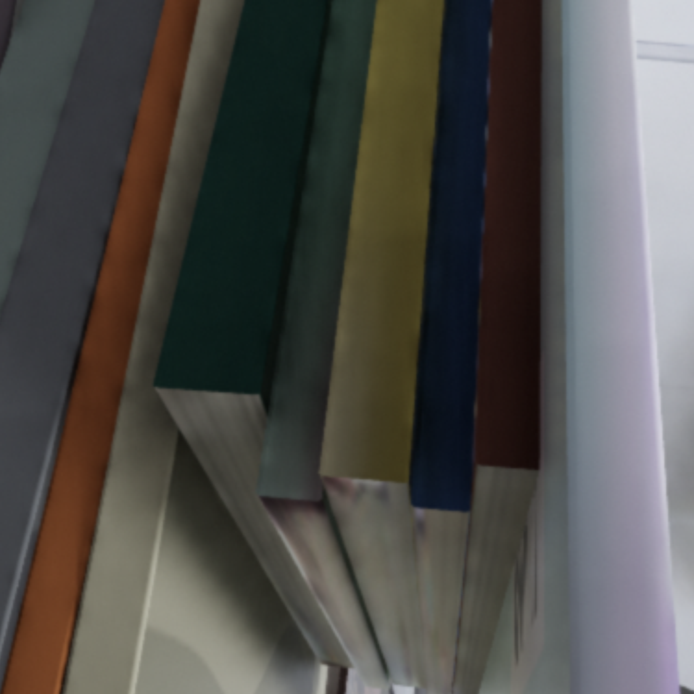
### From where the camera is, is the dark green textbook near column 267, row 108 the more distant one compared to the spot at pixel column 60, row 63? Reply YES or NO.
NO

### If you measured straight from the grey book near column 28, row 435 to the dark green textbook near column 267, row 108 with a ruler, what would you get?
The distance of the grey book near column 28, row 435 from the dark green textbook near column 267, row 108 is about 5.8 cm.

### Estimate the distance between the camera and the grey book near column 28, row 435.
In camera coordinates, the grey book near column 28, row 435 has a depth of 14.1 cm.

